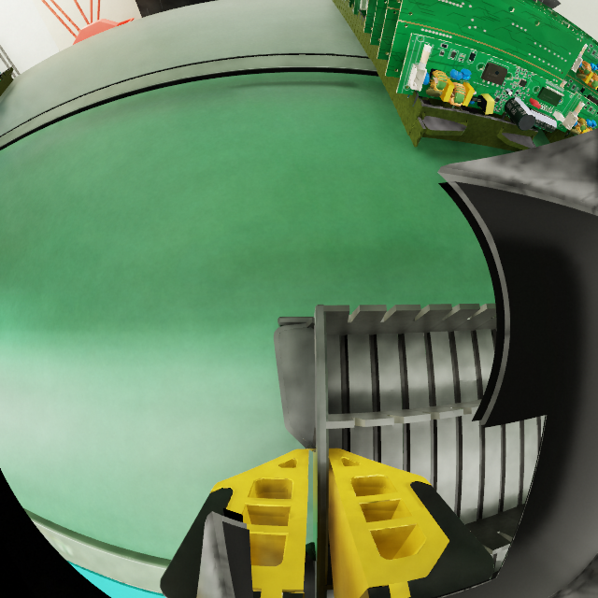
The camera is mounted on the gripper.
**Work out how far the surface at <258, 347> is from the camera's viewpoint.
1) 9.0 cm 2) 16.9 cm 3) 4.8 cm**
2) 16.9 cm

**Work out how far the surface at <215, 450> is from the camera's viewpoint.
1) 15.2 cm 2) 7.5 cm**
1) 15.2 cm

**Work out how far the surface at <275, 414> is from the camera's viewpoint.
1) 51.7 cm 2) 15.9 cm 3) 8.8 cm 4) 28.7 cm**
2) 15.9 cm

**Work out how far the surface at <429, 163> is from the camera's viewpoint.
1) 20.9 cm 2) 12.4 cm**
1) 20.9 cm

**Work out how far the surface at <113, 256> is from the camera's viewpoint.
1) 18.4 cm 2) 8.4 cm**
1) 18.4 cm

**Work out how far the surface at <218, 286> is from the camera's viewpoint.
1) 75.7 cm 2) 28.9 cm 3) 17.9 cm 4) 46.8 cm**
3) 17.9 cm

